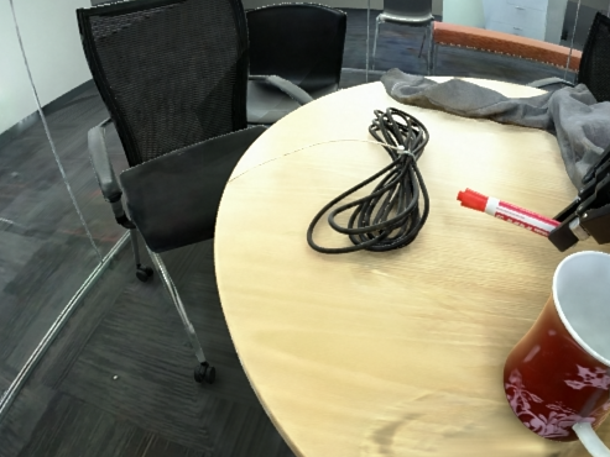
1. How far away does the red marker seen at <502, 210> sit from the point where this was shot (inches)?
Maybe 12.7 inches.
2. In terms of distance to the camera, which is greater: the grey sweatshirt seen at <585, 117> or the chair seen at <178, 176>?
It's the chair.
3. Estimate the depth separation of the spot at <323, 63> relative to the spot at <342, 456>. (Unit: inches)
52.5 inches behind.
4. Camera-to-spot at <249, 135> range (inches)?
44.4 inches, roughly.
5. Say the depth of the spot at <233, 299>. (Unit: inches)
About 12.4 inches from the camera.
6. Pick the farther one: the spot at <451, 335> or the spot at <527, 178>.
The spot at <527, 178> is the farther one.
